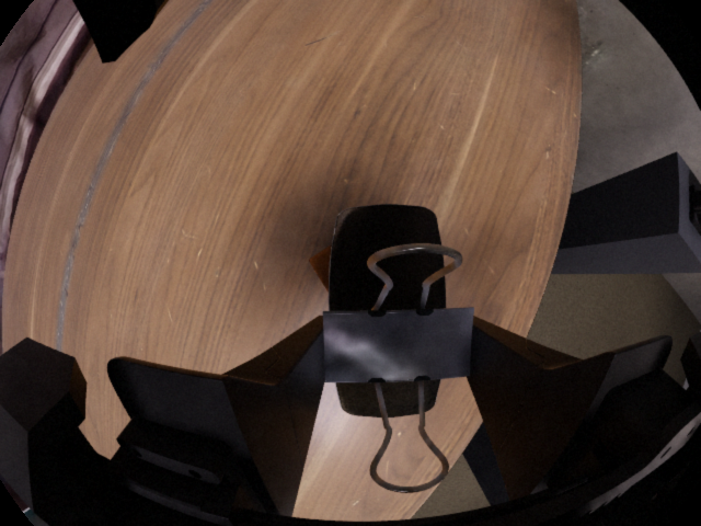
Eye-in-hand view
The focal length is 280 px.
deeper object, the binder clip near (370, 344) vs the spot at pixel (470, 14) - The spot at pixel (470, 14).
the spot at pixel (540, 148) distance from lens - 20.3 cm.
nearer the camera, the spot at pixel (297, 47) or the spot at pixel (542, 469) - The spot at pixel (542, 469).
spatial distance the spot at pixel (540, 148) to the binder clip near (370, 344) - 24.0 cm.
